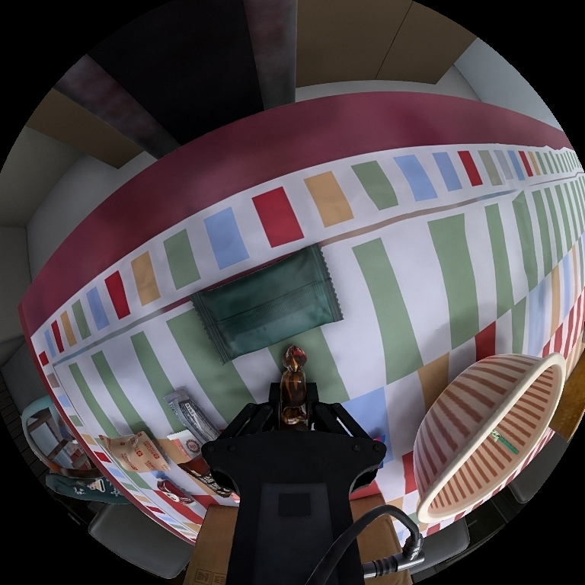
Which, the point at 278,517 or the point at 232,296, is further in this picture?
the point at 232,296

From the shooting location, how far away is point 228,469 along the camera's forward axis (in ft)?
0.230

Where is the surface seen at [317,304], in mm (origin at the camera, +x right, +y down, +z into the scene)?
(16, 8, 139)

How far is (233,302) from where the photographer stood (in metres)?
0.136

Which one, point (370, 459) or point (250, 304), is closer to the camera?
point (370, 459)

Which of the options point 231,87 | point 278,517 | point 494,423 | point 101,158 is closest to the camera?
point 278,517

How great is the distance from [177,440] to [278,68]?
0.349 m

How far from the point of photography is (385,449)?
79 mm

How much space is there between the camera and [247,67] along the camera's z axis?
3.85 inches

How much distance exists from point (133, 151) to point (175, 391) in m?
1.225

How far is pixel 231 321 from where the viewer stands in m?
0.137

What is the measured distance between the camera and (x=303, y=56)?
0.531 metres

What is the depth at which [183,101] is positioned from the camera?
10.9cm

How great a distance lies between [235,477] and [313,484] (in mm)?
33

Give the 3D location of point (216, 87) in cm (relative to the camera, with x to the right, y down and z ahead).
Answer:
(-5.9, -16.1, 10.9)

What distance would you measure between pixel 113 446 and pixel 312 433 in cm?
21.9

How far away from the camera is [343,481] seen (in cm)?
6.5
